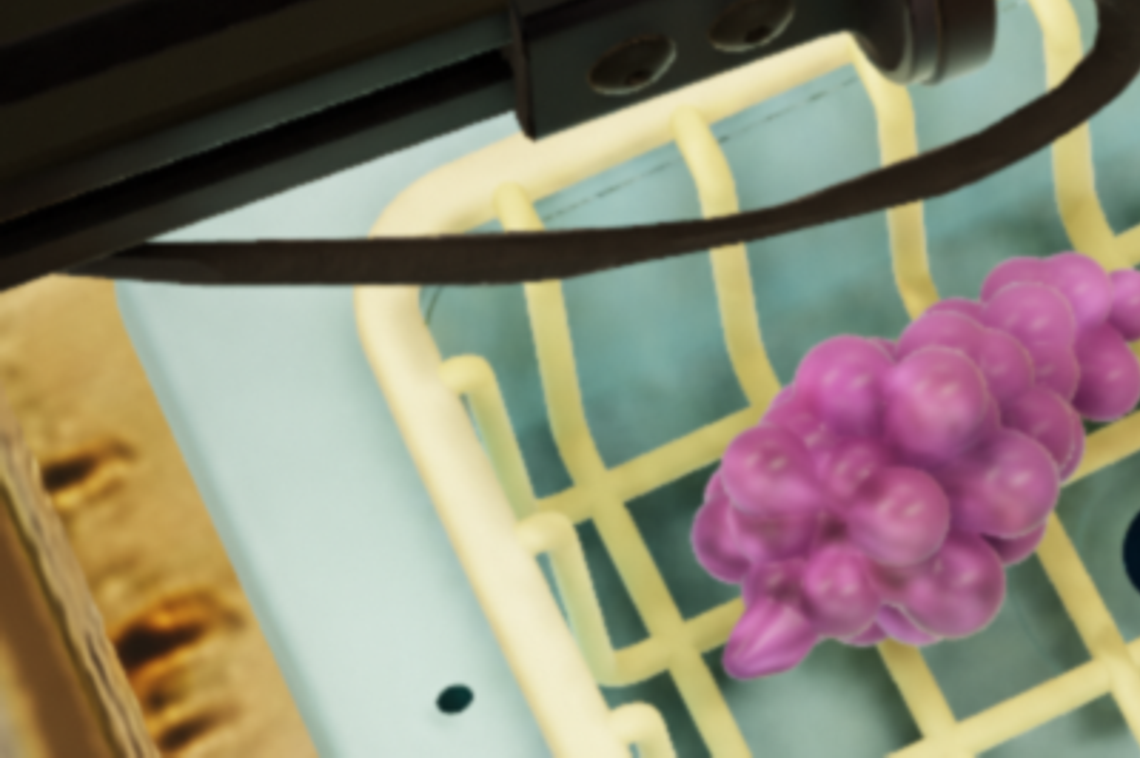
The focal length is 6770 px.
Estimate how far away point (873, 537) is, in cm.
85.1
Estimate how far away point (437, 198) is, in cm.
85.6
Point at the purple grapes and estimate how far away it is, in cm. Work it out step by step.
Location: (893, 514)
Opposite edges: (795, 380), (1040, 542)
Apparent span = √((1040 - 795)² + (542 - 380)²) = 294 px
Physical span ≈ 3.9 cm
Depth = focal length · physical span / apparent span = 6770 · 3.9 / 294 = 89.8 cm
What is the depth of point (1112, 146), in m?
0.917
